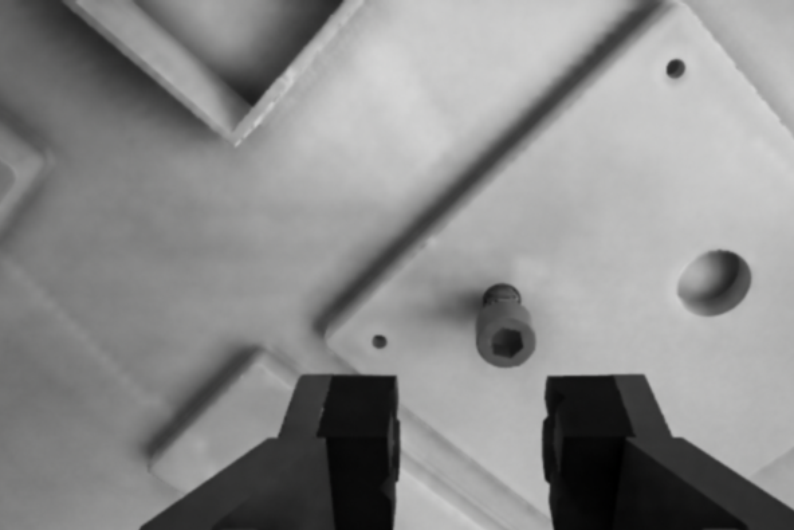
### How far back from the lens is the grey socket head screw near [496, 320]?
A: 23 cm
B: 37 cm
C: 15 cm
C

